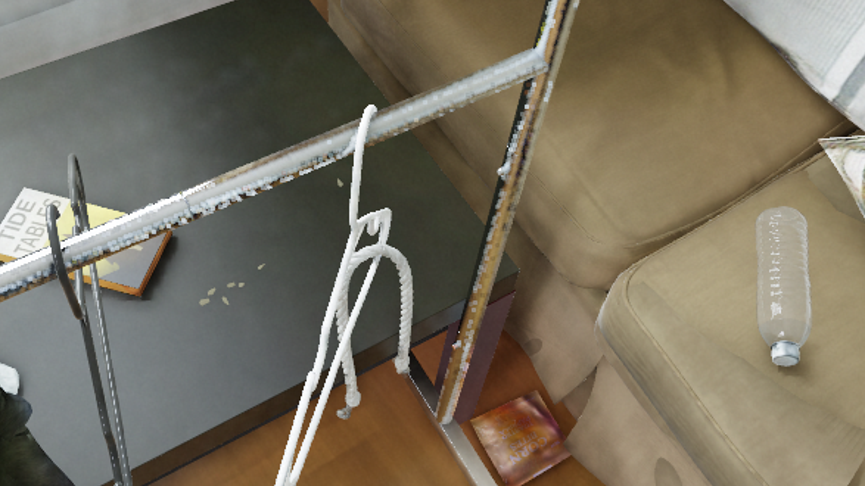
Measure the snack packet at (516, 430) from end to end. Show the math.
Real span ≈ 12.1 cm
Edge pixels: (502, 405), (542, 472)
Span in pixels = √((542 - 502)² + (472 - 405)²) = 78 px
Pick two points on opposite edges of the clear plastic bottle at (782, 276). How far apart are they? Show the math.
Real span ≈ 5.9 cm
Edge pixels: (757, 277), (810, 276)
Span in pixels = √((810 - 757)² + (277 - 276)²) = 53 px
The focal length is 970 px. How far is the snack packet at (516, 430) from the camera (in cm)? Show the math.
Depth = focal length · real span / span in pixels = 970 · 12.1 / 78 = 150.5 cm
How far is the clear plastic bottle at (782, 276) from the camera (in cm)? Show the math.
Depth = focal length · real span / span in pixels = 970 · 5.9 / 53 = 108.0 cm
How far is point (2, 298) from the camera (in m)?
0.620
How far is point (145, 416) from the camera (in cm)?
100.7
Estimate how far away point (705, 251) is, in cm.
119.1
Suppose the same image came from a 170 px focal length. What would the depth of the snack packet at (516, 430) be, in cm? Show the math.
Depth = focal length · real span / span in pixels = 170 · 12.1 / 78 = 26.4 cm
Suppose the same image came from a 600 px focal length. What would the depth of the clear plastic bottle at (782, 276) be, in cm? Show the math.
Depth = focal length · real span / span in pixels = 600 · 5.9 / 53 = 66.8 cm
